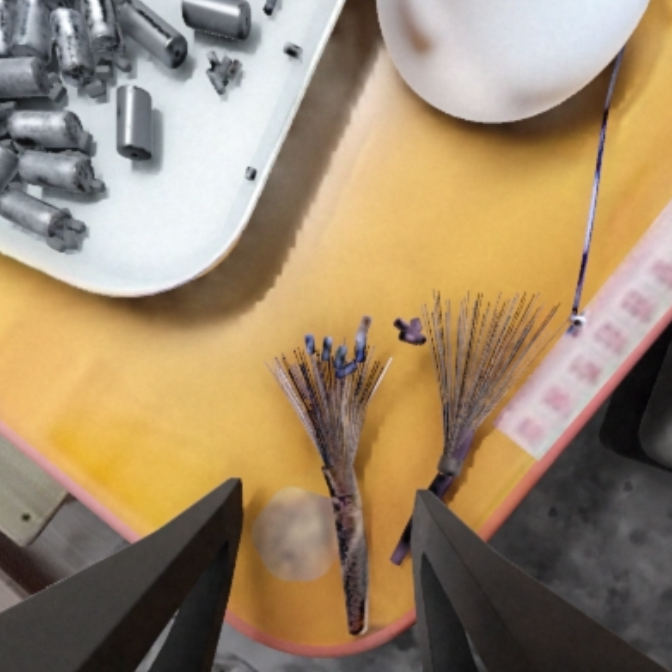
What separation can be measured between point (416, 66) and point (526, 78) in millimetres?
24

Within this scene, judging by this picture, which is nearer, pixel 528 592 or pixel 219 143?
pixel 528 592

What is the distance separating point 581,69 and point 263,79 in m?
0.07

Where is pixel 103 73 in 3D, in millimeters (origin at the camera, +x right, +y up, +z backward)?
(-58, 65, -123)

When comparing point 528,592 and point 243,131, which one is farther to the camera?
point 243,131

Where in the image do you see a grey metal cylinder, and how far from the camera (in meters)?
[54, 174], 0.117 meters

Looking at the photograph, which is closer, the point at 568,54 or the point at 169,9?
the point at 568,54

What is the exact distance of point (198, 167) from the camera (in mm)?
123

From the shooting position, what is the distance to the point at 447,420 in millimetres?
106

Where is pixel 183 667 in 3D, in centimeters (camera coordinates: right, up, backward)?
(-2.8, -6.2, -8.2)

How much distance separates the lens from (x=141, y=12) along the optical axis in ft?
0.39

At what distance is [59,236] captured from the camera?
0.395 feet

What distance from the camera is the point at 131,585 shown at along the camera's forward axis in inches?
2.33

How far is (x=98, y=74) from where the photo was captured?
0.12 m

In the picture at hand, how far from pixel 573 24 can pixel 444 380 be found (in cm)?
7.5

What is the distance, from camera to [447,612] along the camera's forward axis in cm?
9.1

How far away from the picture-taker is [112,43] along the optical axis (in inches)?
4.73
